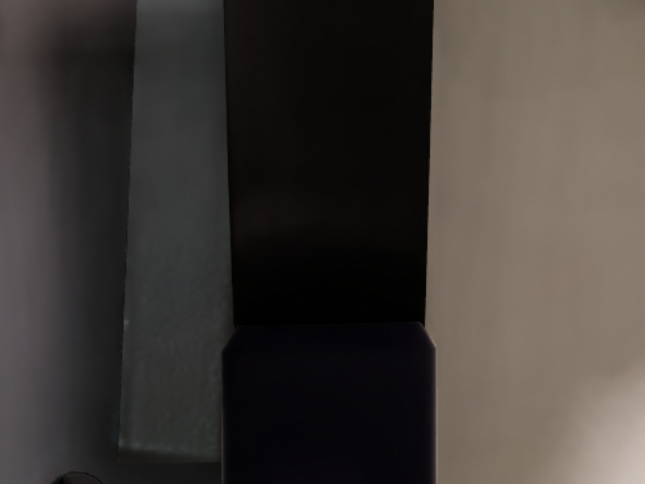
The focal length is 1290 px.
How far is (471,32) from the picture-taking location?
173 mm

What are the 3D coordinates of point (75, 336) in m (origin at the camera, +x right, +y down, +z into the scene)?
(-0.029, 0.011, 0.157)

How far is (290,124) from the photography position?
10.1cm

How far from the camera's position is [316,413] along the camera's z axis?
0.099m

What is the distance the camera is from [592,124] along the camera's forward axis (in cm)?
17.5

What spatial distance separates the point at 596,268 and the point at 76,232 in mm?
73

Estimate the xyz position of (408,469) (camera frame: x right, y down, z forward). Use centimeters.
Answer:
(0.7, 1.8, 10.0)

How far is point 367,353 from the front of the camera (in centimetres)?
9.9

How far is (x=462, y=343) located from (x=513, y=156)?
0.029 m

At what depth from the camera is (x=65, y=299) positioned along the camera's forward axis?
0.509 ft

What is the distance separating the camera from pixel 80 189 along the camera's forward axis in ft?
0.495

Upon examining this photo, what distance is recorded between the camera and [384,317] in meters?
0.102

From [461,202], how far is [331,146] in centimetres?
8.2

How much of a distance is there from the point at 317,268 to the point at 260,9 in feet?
0.067

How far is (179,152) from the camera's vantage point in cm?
15.1

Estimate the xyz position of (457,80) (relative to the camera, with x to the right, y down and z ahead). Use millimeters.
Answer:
(18, -22, 175)

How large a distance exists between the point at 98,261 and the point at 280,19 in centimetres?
6.2
